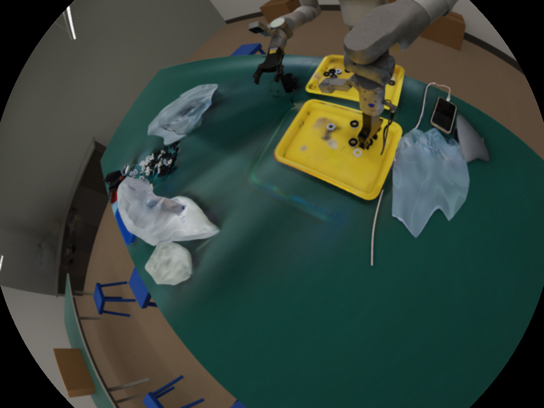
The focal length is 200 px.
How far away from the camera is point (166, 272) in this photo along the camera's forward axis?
576mm

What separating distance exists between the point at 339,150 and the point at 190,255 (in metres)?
0.60

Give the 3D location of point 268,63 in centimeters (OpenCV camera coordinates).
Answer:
(-1.3, -46.9, 53.6)

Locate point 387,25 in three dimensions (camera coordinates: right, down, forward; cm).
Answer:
(17.5, -27.1, 17.1)

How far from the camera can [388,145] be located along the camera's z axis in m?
0.47

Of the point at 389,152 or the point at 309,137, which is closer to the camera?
the point at 389,152

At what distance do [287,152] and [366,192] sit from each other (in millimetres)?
273

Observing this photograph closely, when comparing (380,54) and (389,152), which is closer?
(380,54)

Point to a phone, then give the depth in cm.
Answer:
[445,119], 40.1 cm

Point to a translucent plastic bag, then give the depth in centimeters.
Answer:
(443, 179), 37.3 centimeters

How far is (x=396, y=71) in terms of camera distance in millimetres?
512

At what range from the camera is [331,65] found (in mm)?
644

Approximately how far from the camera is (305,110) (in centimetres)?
59.6

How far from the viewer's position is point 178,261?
0.59m

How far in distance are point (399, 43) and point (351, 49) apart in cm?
10.0

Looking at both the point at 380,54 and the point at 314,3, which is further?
the point at 314,3

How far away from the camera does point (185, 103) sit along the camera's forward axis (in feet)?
2.56

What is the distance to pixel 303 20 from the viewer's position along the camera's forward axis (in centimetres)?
54.8

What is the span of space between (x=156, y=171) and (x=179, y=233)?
0.49 metres
